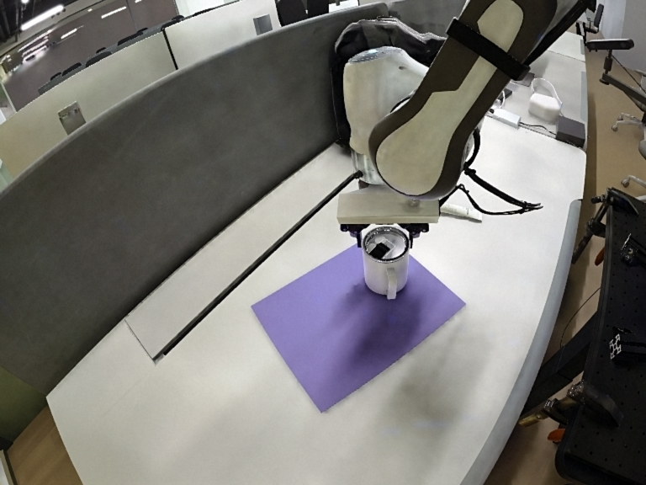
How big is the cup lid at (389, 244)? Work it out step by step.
Real span ≈ 8.5 cm
Edges: (361, 244), (410, 244)
Span in pixels = 410 − 361 = 49 px
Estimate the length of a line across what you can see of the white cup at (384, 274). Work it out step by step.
Real span ≈ 8.1 cm
Edges: (364, 275), (407, 274)
Span in pixels = √((407 − 364)² + (275 − 274)²) = 43 px
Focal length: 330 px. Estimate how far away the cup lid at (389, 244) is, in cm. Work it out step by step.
Depth = focal length × real span / span in pixels = 330 × 8.5 / 49 = 57.2 cm
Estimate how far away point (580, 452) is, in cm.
27.0
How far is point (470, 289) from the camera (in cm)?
58.9
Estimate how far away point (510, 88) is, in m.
1.227
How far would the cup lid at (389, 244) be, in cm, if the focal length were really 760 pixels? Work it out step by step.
Depth = focal length × real span / span in pixels = 760 × 8.5 / 49 = 131.8 cm
